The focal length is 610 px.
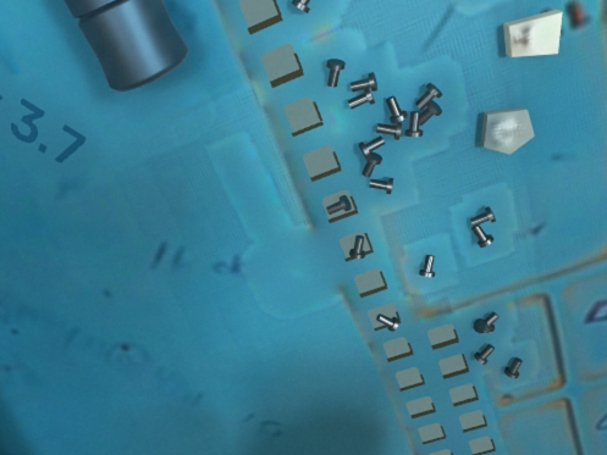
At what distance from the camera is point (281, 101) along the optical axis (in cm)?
9.5

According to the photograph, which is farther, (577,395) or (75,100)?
(577,395)

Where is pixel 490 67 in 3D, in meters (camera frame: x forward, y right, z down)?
(0.094, 0.028, -0.024)

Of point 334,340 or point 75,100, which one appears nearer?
point 75,100

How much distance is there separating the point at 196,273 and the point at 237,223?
0.043 feet

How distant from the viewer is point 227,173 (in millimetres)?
100

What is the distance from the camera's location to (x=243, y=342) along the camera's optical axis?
11.8 centimetres

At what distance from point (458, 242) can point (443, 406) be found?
0.132 feet

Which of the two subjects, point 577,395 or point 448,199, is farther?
point 577,395

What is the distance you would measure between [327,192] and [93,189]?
0.039 m

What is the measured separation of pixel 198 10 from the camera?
87 millimetres

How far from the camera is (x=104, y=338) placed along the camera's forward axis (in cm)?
11.5

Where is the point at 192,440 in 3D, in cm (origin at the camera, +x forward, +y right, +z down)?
(13.0, -2.4, 4.7)

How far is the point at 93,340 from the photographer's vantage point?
11.5 centimetres

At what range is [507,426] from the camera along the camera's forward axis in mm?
133

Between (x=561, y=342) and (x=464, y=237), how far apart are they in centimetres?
3.3

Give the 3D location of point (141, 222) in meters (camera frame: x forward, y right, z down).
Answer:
(0.103, -0.028, -0.001)

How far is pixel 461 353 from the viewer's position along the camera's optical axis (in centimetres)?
12.2

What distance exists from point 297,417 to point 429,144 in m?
0.065

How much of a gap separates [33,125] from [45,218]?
17 millimetres

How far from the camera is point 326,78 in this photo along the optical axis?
0.306 ft
